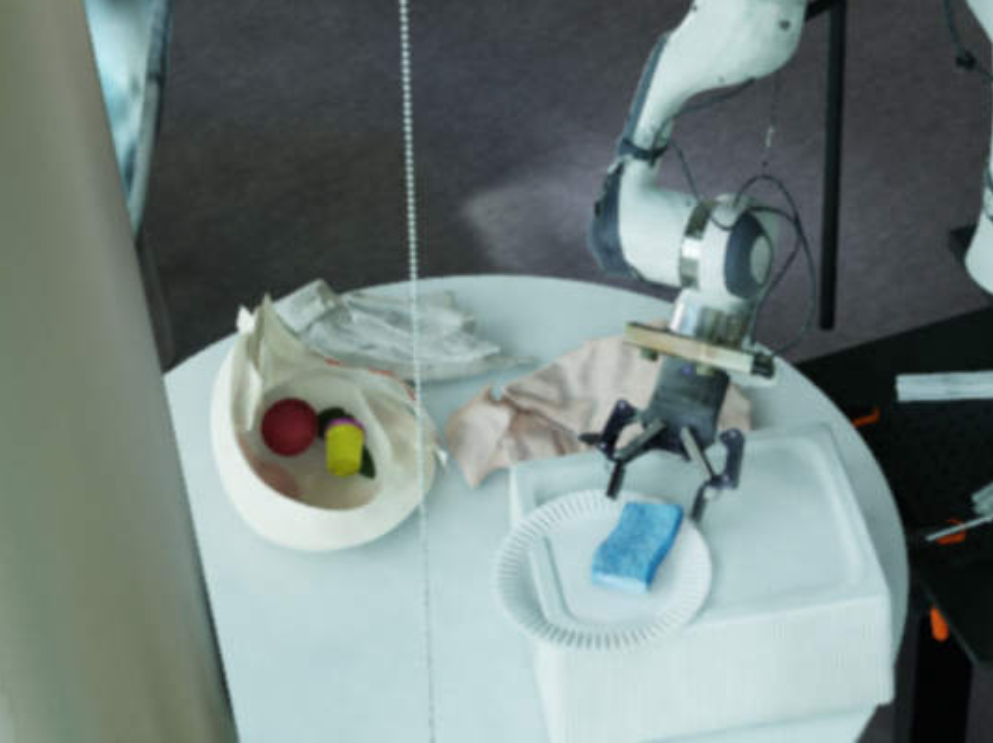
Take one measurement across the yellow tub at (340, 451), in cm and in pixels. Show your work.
Actual span ≈ 6.8 cm
Edge pixels: (345, 418), (345, 476)
Span in pixels = 476 - 418 = 58 px
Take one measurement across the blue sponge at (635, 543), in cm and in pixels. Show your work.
Actual span ≈ 5.9 cm
Edge pixels: (613, 532), (663, 558)
Span in pixels = √((663 - 613)² + (558 - 532)²) = 56 px
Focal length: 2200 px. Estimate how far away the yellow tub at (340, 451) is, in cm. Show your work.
Depth = focal length × actual span / span in pixels = 2200 × 6.8 / 58 = 257.9 cm
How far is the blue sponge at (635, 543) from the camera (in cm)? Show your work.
Depth = focal length × actual span / span in pixels = 2200 × 5.9 / 56 = 231.8 cm
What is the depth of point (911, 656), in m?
2.959
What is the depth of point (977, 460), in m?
2.752
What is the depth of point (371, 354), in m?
2.699
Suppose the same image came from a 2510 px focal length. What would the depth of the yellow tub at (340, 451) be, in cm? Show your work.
Depth = focal length × actual span / span in pixels = 2510 × 6.8 / 58 = 294.3 cm
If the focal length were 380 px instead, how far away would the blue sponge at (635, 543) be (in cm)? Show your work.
Depth = focal length × actual span / span in pixels = 380 × 5.9 / 56 = 40.0 cm
